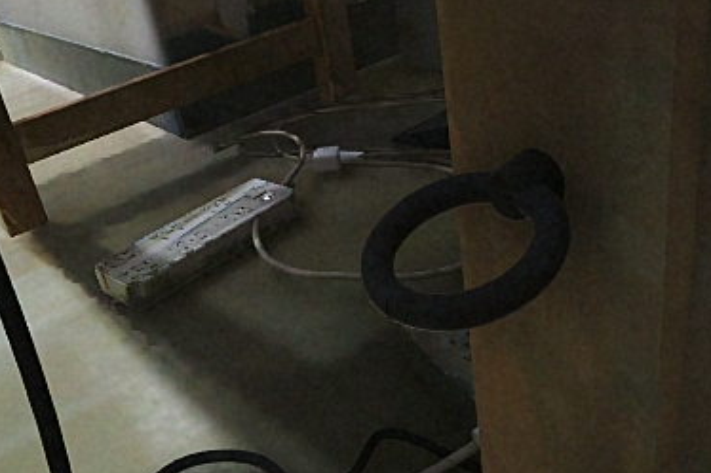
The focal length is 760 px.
The depth of the white power strip at (139,263) is 28 inches.
In the real world, the longest dimension of the white power strip at (139,263) is about 8 inches.
